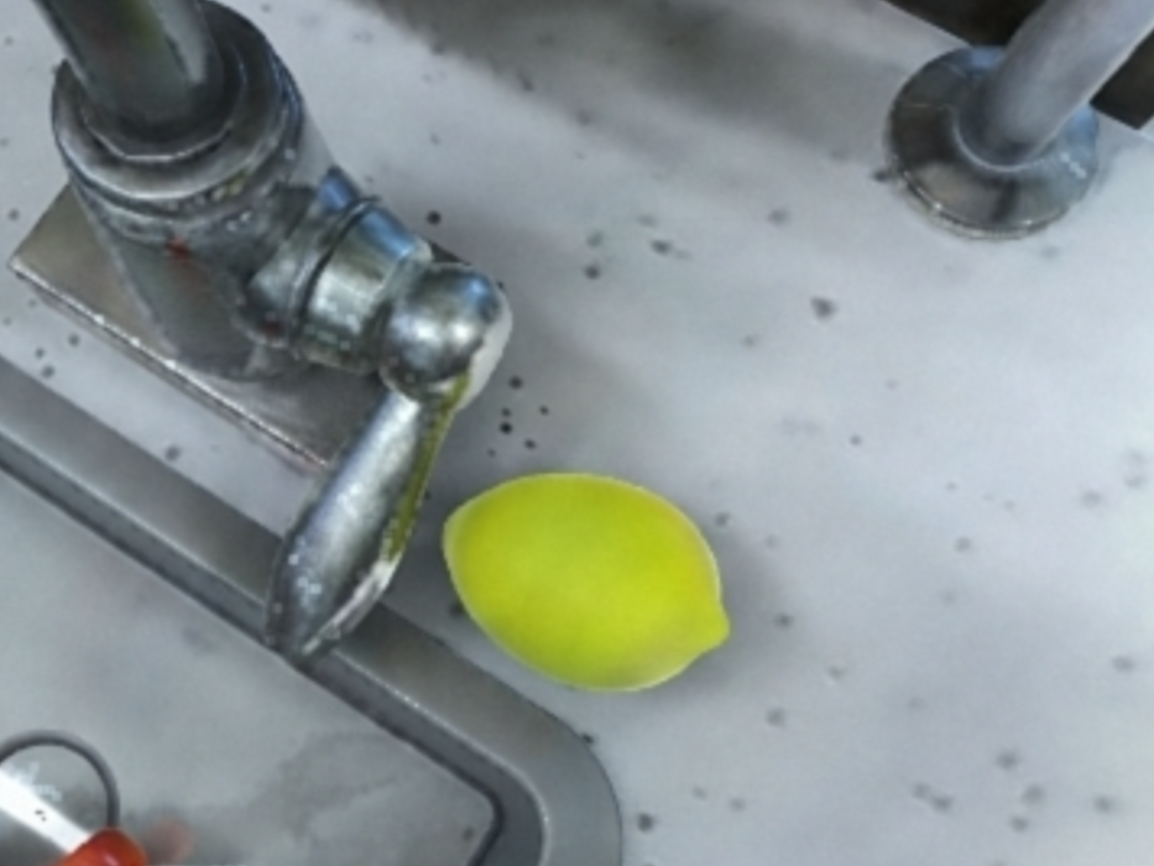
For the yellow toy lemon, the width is two inches.
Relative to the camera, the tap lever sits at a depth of seven inches.
